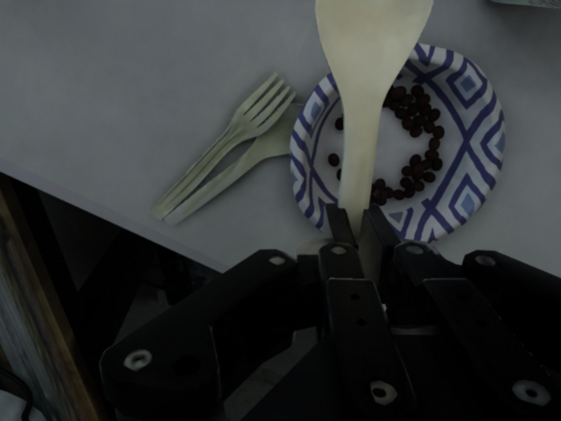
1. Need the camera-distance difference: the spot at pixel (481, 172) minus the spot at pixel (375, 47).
166 mm
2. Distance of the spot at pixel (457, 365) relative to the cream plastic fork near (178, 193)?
277 mm
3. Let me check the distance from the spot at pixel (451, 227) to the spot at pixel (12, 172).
333 mm
